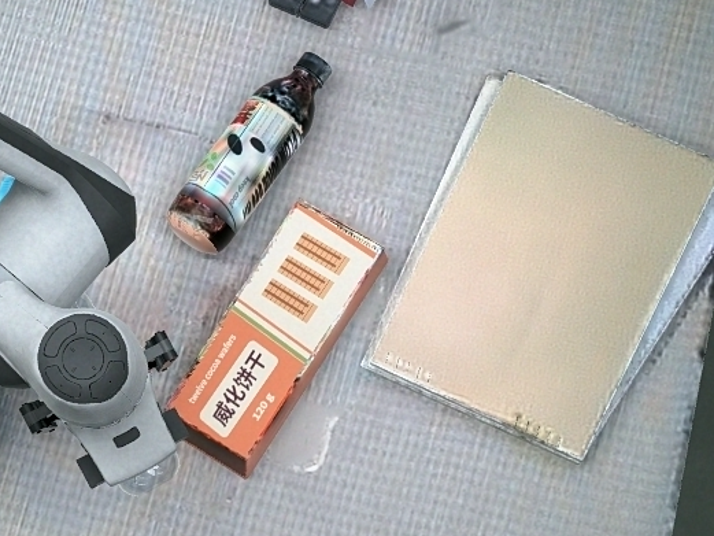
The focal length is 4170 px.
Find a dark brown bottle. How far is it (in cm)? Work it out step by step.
Pixel: (274, 137)
Edge pixels: (186, 243), (308, 72)
Apparent size = sqrt((308 - 186)^2 + (243 - 72)^2) = 210 px
True size ≈ 18.6 cm
Distance = focal length * true size / apparent size = 4170 * 18.6 / 210 = 369.3 cm
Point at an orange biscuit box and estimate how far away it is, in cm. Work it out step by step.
Pixel: (330, 276)
Edge pixels: (201, 452), (346, 224)
Apparent size = sqrt((346 - 201)^2 + (452 - 224)^2) = 270 px
True size ≈ 23.5 cm
Distance = focal length * true size / apparent size = 4170 * 23.5 / 270 = 362.9 cm
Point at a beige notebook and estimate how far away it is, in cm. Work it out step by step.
Pixel: (559, 252)
Edge pixels: (475, 413), (617, 116)
Apparent size = sqrt((617 - 475)^2 + (413 - 116)^2) = 329 px
True size ≈ 29.5 cm
Distance = focal length * true size / apparent size = 4170 * 29.5 / 329 = 373.9 cm
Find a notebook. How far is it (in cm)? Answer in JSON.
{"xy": [476, 113], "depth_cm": 366.6}
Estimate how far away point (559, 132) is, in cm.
364.9
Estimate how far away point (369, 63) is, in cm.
369.4
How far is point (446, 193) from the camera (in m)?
3.65
